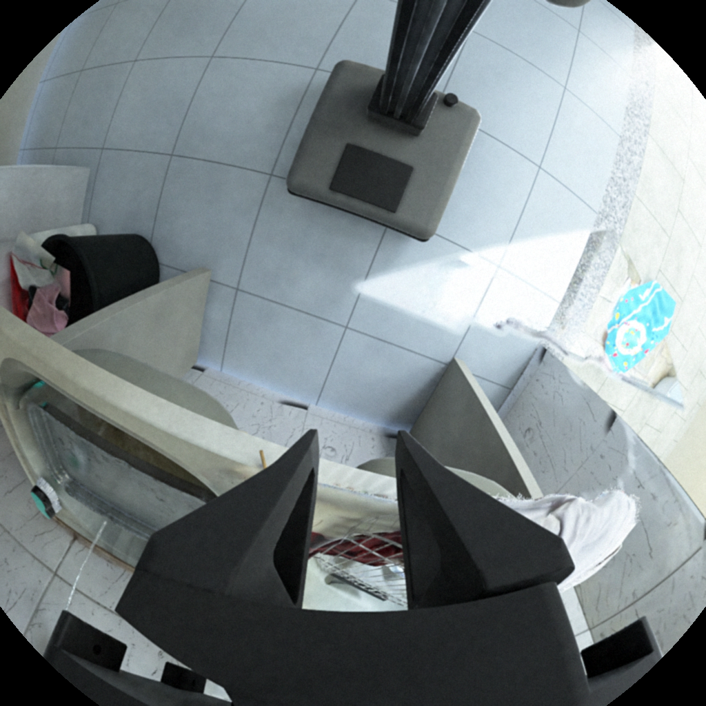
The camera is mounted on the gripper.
Q: How far past the fingertips, in the pointing direction, is the spot at (128, 377)?
A: Approximately 20.7 centimeters
Q: How far past the fingertips, in the pointing direction, is the spot at (360, 537)?
A: Approximately 10.1 centimeters
Q: How far past the fingertips, in the pointing direction, is the spot at (458, 473)?
A: Approximately 26.1 centimeters
Q: the move, not forward, that aims the claw at the spot at (458, 473)?
A: Right: 18.1 centimeters, then down: 31.6 centimeters
Q: Along the hand's up/down axis, how far is the spot at (360, 537) from the gripper's pointing line?
A: Down: 24.9 centimeters
Q: What left-right shift would put the TCP in line with the spot at (360, 537)?
A: Right: 0.6 centimeters
